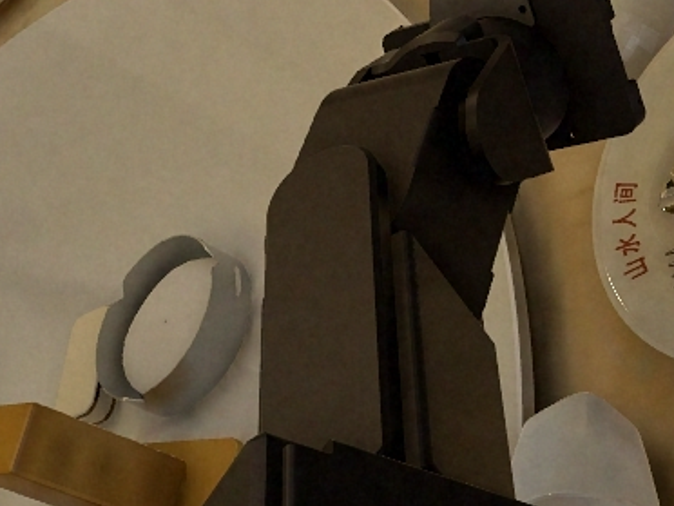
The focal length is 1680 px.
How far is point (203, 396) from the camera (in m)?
0.934
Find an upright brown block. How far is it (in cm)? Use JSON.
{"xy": [129, 485], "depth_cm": 87.7}
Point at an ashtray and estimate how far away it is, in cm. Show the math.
Location: (196, 334)
Edges: (135, 406), (214, 246)
Apparent size = √((214 - 135)² + (406 - 246)²) = 178 px
Real size ≈ 9.7 cm
Depth = focal length × real size / apparent size = 1680 × 9.7 / 178 = 91.6 cm
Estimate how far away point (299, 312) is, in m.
0.519
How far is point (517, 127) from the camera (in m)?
0.618
